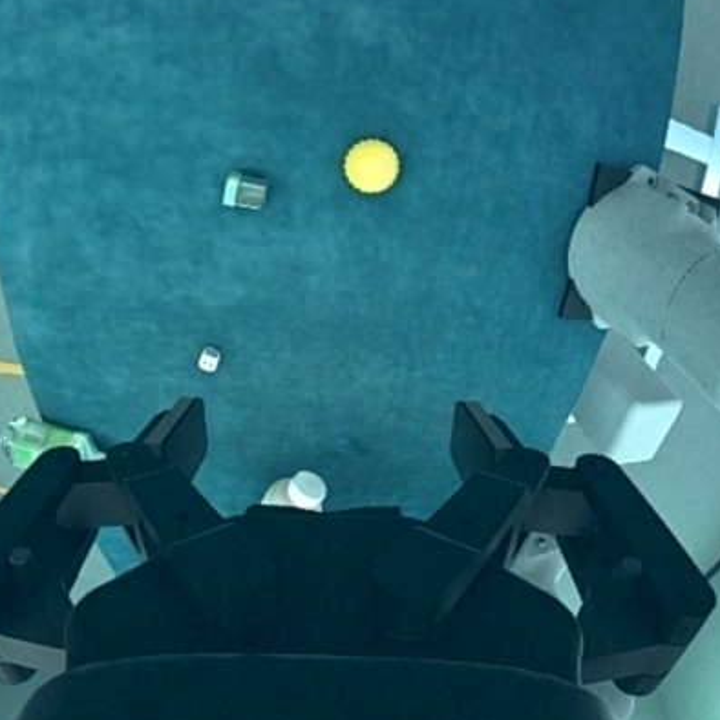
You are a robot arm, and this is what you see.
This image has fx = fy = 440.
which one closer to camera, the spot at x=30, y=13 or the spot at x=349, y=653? the spot at x=349, y=653
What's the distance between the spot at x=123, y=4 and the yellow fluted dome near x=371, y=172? roughly 26.4cm
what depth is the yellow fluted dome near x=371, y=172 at roughly 33.5cm
